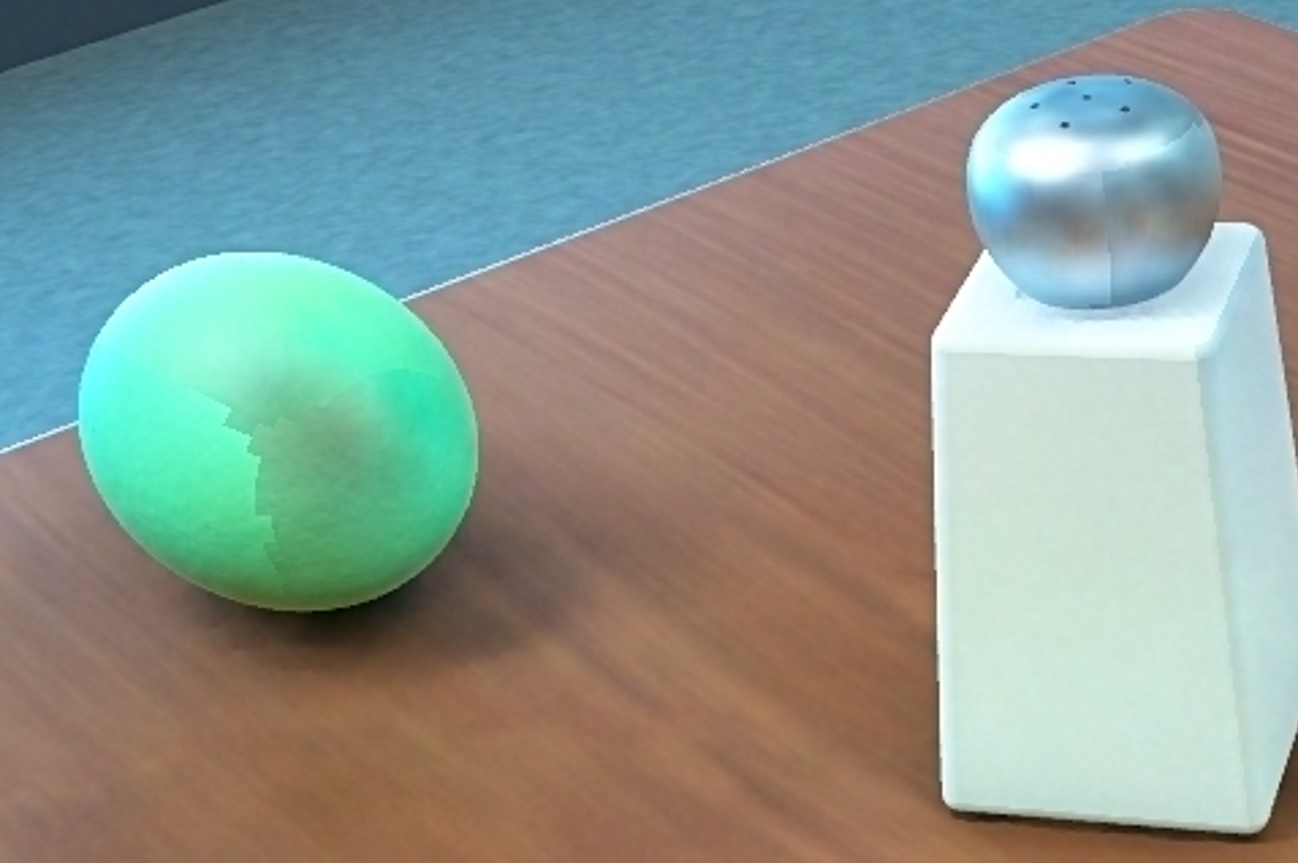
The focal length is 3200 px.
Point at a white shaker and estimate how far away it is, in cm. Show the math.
Pixel: (1152, 655)
Edge pixels: (1116, 76), (1134, 824)
Apparent size = sqrt((1134 - 1116)^2 + (824 - 76)^2) = 748 px
Physical size: about 7.8 cm
Depth = focal length * physical size / apparent size = 3200 * 7.8 / 748 = 33.4 cm
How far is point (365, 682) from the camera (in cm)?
37.7
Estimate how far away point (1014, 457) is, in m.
0.319
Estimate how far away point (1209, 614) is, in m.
0.319
